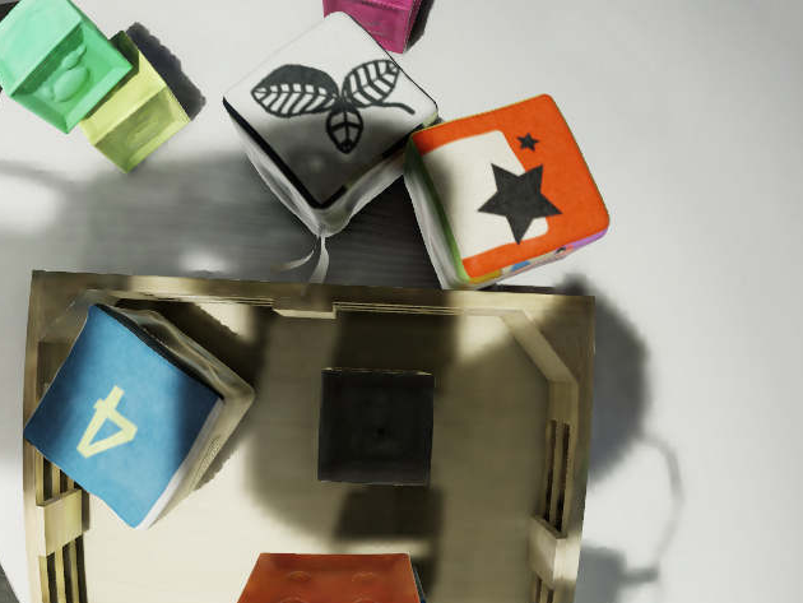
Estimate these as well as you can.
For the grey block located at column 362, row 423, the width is 2.1 in.
